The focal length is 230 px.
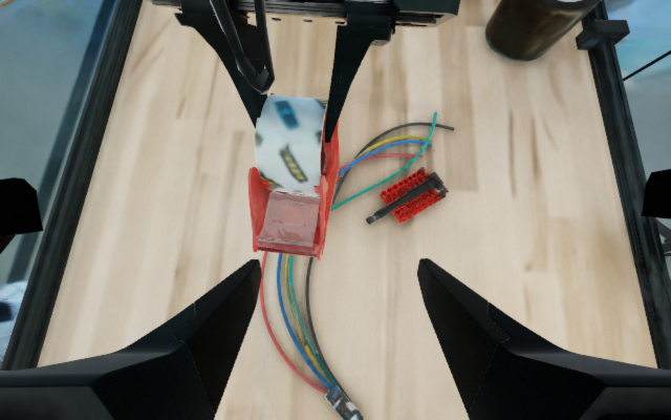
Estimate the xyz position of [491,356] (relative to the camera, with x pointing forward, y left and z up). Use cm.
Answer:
(6.8, -4.5, -4.3)

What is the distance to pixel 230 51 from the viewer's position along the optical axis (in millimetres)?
145

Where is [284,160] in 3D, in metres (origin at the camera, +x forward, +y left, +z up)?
(0.176, 0.038, 0.037)

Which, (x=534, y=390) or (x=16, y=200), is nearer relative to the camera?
(x=16, y=200)

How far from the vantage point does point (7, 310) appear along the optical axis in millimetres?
918

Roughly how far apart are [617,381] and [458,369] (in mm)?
50

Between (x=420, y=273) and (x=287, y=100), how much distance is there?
158 mm

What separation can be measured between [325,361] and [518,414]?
0.253 metres

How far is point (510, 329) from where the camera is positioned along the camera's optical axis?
7.1cm

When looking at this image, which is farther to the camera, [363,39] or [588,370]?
[363,39]

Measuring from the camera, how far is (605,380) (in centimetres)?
4.3

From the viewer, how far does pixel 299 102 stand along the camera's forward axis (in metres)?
0.182

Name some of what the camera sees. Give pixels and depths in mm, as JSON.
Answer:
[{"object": "tape roll", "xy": [290, 132], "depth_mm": 171}, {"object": "red block", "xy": [408, 207], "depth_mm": 298}]

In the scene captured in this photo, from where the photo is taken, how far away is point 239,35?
0.468 feet

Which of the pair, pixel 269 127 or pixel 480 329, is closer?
pixel 480 329

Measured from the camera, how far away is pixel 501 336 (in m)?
0.068

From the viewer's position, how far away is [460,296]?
0.085 meters

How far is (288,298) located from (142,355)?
0.787ft
